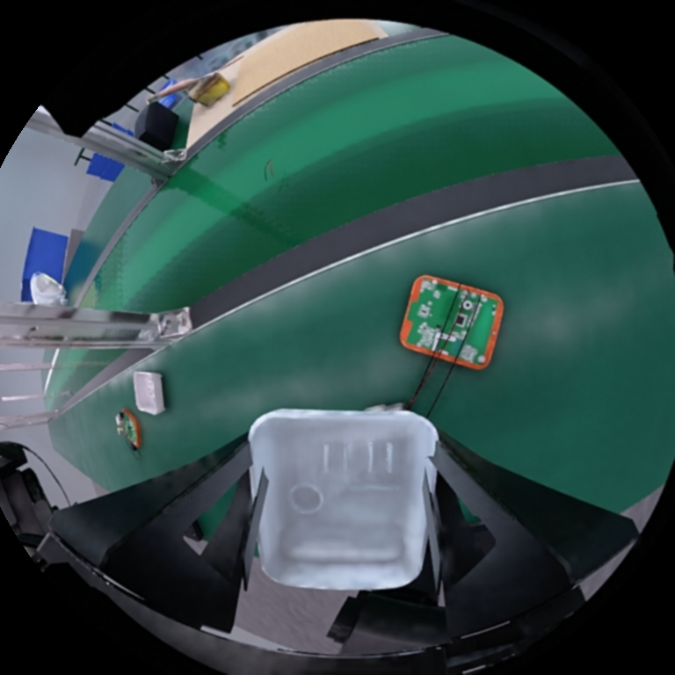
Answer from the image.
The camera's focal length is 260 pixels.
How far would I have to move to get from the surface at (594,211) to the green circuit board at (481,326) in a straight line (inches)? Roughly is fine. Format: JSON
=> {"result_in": 7}
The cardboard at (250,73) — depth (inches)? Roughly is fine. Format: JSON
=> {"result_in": 13}
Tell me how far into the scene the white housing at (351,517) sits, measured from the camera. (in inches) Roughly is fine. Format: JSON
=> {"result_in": 4}
